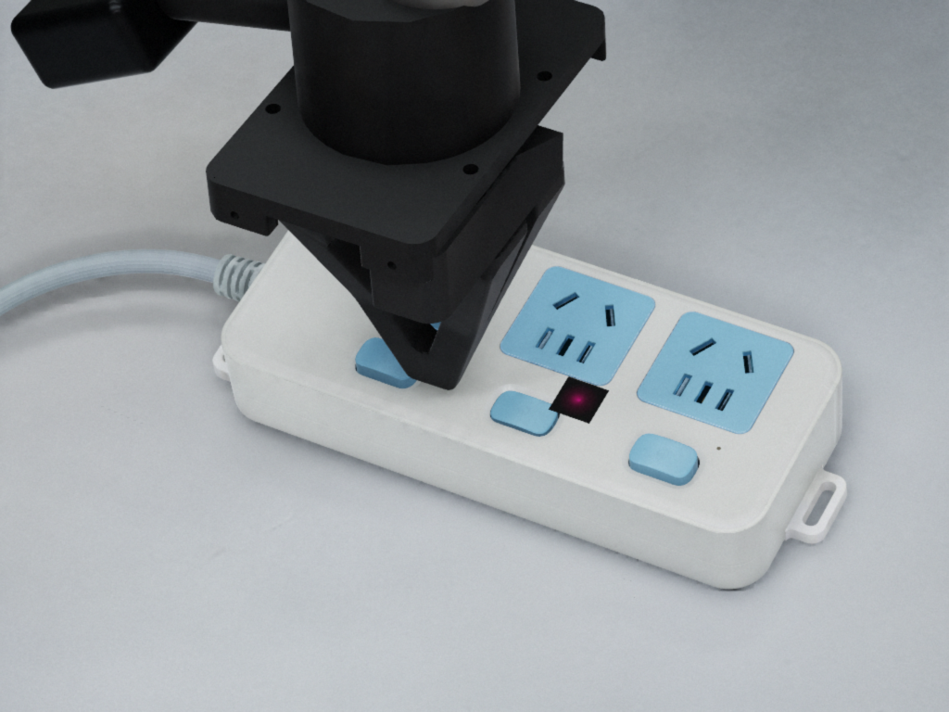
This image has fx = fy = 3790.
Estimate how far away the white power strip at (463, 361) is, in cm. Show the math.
Physical span ≈ 19.1 cm
Edges: (213, 278), (846, 490)
Span in the image = sqrt((846 - 213)^2 + (490 - 278)^2) = 668 px
Depth = focal length * physical span / span in the image = 3790 * 19.1 / 668 = 108.4 cm
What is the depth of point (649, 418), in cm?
102.5
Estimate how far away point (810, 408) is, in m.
1.022
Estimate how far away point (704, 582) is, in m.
1.022
